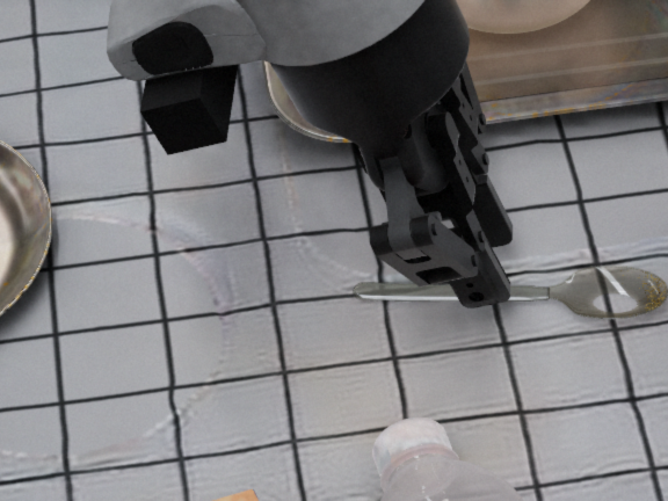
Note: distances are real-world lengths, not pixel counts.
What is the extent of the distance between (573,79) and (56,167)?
0.24 metres

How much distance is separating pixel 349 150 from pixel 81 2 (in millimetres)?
168

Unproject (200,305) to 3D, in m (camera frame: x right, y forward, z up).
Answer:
(-0.058, 1.042, -0.024)

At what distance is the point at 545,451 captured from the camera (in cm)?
98.1

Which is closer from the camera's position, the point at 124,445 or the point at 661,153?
the point at 124,445

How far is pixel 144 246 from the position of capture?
3.499 ft

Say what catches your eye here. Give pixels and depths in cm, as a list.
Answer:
- grey spoon (639, 289): 103.4 cm

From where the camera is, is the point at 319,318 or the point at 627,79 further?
the point at 627,79

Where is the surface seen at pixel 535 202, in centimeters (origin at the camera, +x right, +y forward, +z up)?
(9.0, 107.4, 2.2)

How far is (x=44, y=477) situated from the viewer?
98.4 centimetres

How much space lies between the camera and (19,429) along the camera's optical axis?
1001 millimetres

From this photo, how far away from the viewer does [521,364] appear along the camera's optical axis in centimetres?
101.2

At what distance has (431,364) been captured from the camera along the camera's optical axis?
1014mm

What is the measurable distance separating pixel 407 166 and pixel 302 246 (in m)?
0.14

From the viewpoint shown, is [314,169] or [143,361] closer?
[143,361]

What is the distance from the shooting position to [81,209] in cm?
108.2

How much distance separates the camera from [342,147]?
110.2 cm

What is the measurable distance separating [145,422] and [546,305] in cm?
18.0
